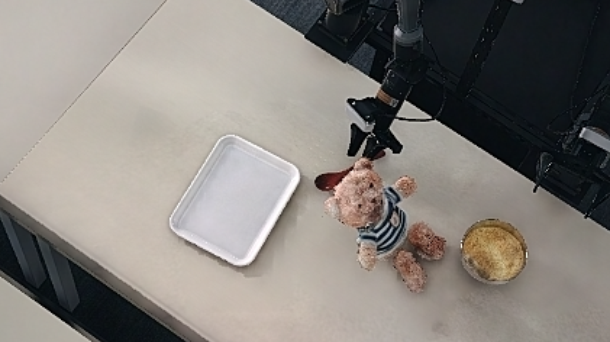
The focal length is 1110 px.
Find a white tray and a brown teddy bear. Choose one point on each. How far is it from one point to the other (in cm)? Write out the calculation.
White tray: at (236, 171), depth: about 234.7 cm
Brown teddy bear: at (362, 186), depth: about 216.5 cm
Offset across the image: about 25.8 cm
Depth offset = 234.7 - 216.5 = 18.2 cm
Distance = sqrt(offset across the image^2 + depth offset^2) = sqrt(25.8^2 + 18.2^2) = 31.6 cm
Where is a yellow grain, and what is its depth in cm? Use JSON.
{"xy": [503, 249], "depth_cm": 228.1}
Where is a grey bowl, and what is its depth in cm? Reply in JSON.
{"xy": [504, 225], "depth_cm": 229.2}
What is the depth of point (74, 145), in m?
2.343
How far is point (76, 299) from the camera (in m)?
2.947
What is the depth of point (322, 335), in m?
2.232
